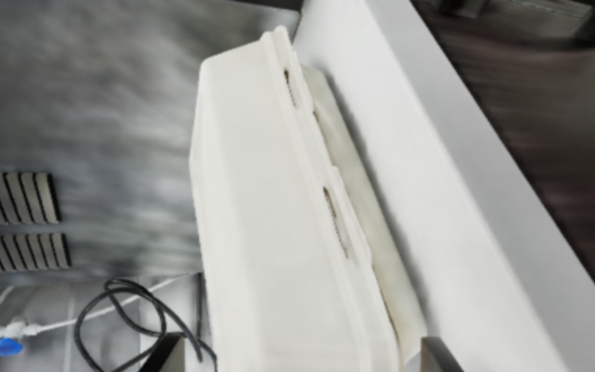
Prompt: Would the beige takeout container seen at <309, 204> be more than 50 centimetres from the camera in this shot? Write 1 for yes and 0 for no.
Response: 0

Prompt: Tell me how far into the scene point <281, 265> sits, measured from the camera. In cm, please. Roughly is fine. Write numbers in words.
Response: eighteen centimetres

Prompt: What is the depth separation between point <288, 165> and point <552, 88>, the farther of the two, in cm? Roughly is fine. Write numbers in words.
Response: ten centimetres

